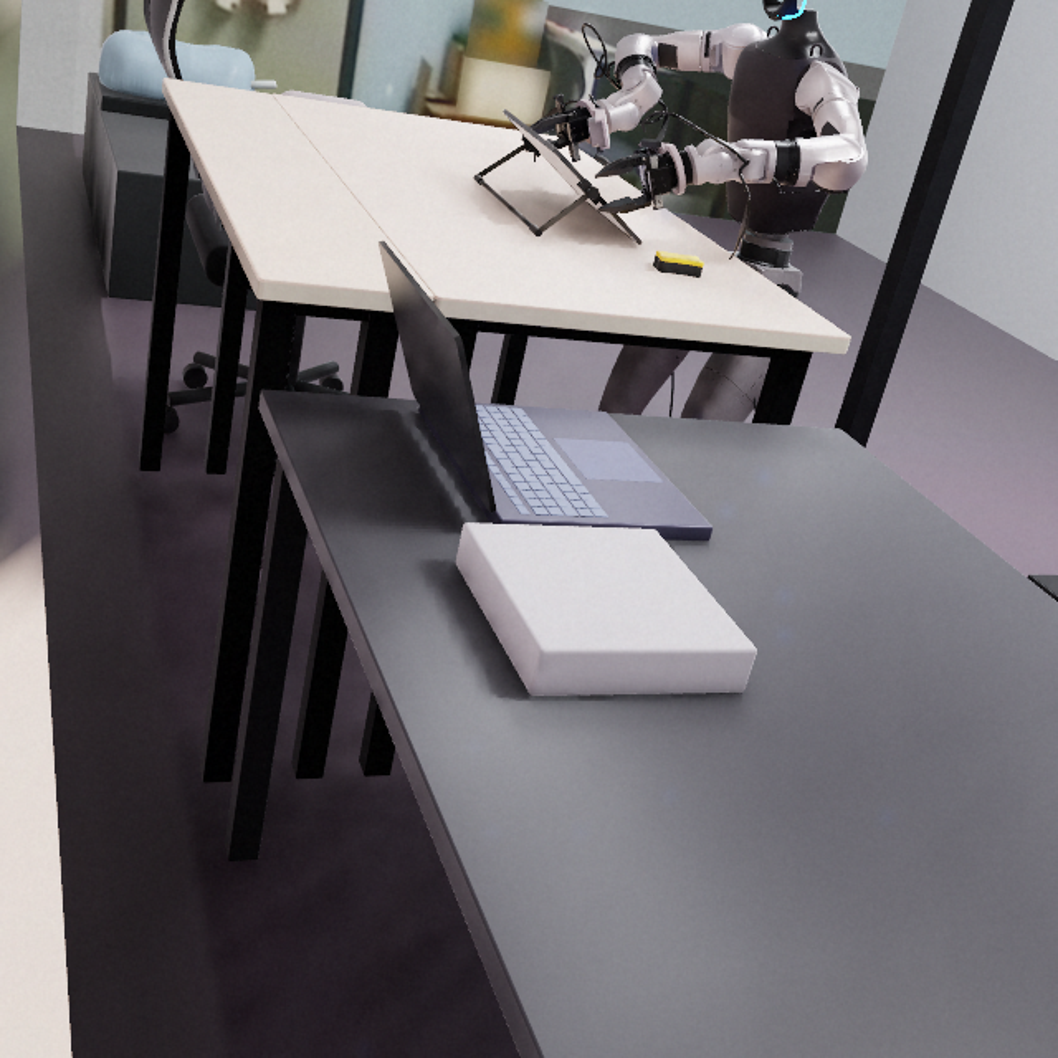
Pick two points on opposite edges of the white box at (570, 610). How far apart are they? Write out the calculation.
Real size ≈ 21.8 cm
Edges: (481, 608), (730, 616)
Size in pixels = √((730 − 481)² + (616 − 608)²) = 249 px
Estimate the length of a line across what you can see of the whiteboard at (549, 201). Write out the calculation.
Real size ≈ 10.9 cm
Edges: (527, 226), (578, 170)
Size in pixels = √((578 − 527)² + (226 − 170)²) = 76 px
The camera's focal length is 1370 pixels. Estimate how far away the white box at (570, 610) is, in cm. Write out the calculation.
Distance = focal length × real size ÷ size in pixels = 1370 × 21.8 ÷ 249 = 119.9 cm
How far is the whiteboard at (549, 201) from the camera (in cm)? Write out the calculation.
Distance = focal length × real size ÷ size in pixels = 1370 × 10.9 ÷ 76 = 196.5 cm
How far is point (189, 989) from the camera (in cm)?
160.2
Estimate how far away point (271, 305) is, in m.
1.603
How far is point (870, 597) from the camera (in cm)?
140.1
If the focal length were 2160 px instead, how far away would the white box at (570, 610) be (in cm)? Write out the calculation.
Distance = focal length × real size ÷ size in pixels = 2160 × 21.8 ÷ 249 = 189.1 cm
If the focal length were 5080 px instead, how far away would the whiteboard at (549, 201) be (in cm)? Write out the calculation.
Distance = focal length × real size ÷ size in pixels = 5080 × 10.9 ÷ 76 = 728.6 cm
